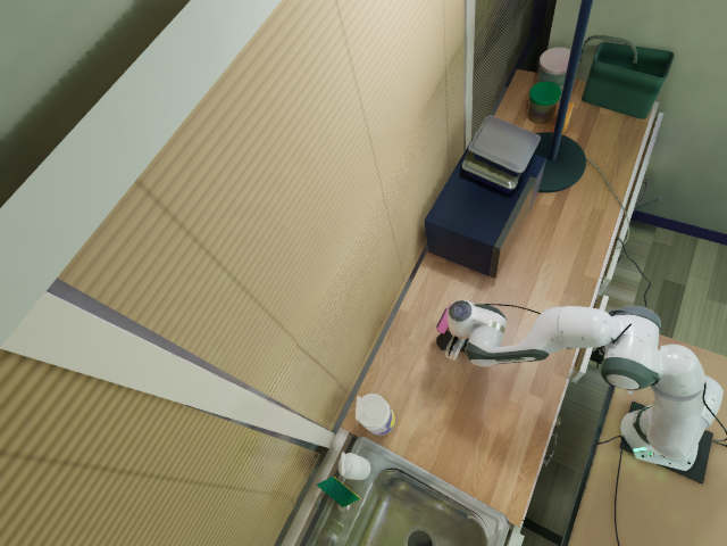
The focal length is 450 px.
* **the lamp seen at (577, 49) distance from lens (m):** 1.43
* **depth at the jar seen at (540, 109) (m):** 1.96
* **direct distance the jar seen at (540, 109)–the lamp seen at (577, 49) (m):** 0.54
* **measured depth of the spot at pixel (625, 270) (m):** 2.59
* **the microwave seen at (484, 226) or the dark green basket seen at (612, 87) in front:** microwave
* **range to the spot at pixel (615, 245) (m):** 1.80
